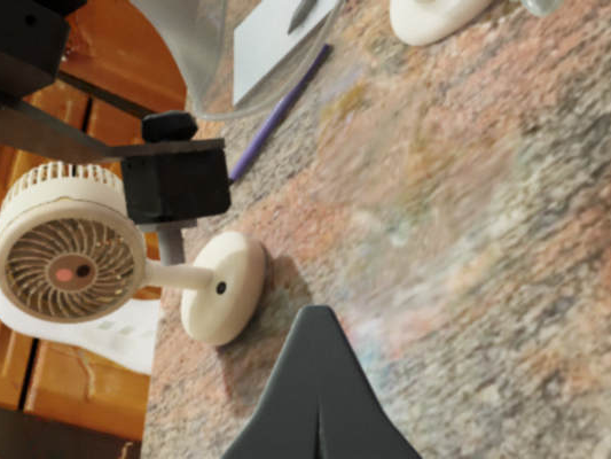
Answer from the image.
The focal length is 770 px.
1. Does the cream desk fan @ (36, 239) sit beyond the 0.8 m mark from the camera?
No.
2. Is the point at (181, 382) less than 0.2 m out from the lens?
No.
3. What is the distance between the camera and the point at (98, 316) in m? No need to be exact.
0.46
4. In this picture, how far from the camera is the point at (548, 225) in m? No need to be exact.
0.33
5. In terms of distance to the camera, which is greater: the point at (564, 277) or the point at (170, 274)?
point at (170, 274)
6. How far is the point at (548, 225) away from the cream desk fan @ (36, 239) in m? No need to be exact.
0.27
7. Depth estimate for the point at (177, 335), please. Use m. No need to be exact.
0.57
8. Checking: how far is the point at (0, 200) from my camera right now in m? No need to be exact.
1.68
